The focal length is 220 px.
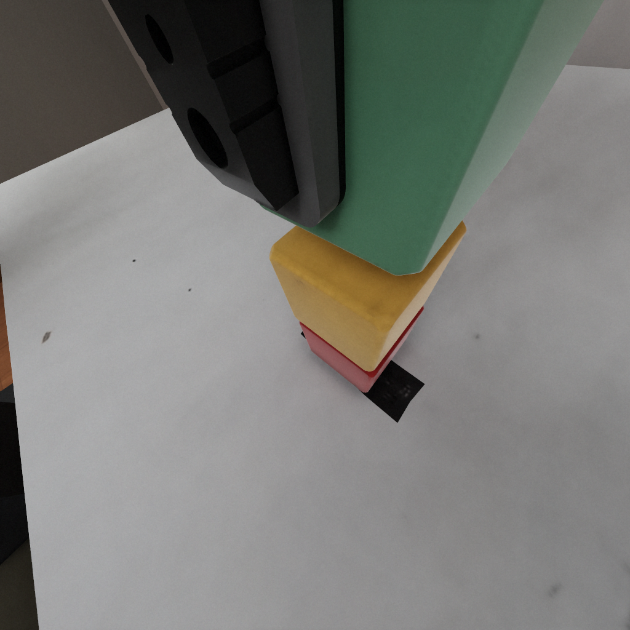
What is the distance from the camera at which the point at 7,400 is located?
3.438ft

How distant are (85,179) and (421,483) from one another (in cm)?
57.2

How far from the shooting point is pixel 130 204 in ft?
0.945

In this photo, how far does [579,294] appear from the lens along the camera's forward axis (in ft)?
0.487

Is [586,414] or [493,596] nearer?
[493,596]

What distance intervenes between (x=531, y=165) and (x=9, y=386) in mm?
2030

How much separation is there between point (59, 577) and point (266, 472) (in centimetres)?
11.5

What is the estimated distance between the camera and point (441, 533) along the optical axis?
0.332 ft

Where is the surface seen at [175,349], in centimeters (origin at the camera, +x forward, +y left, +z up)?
(16.9, 11.0, -2.7)

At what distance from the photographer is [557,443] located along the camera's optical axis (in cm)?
11.2

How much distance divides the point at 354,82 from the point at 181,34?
0.017 meters

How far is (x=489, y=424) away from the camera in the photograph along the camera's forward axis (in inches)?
4.70

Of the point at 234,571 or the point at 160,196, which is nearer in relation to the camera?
the point at 234,571

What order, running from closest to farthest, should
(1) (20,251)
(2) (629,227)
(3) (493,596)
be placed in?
(3) (493,596) → (2) (629,227) → (1) (20,251)

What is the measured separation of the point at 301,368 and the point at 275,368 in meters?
0.019

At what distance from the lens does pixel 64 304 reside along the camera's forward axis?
0.691 feet

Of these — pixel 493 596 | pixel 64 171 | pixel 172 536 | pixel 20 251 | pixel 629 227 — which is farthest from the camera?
pixel 64 171

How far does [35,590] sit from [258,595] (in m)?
0.118

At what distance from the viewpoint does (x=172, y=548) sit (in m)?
0.111

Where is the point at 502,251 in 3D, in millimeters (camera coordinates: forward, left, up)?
(174, -151, 51)

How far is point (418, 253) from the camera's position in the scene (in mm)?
36

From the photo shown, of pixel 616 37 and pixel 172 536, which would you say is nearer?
pixel 172 536

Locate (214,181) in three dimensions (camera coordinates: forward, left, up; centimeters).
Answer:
(28.8, 13.5, 17.8)
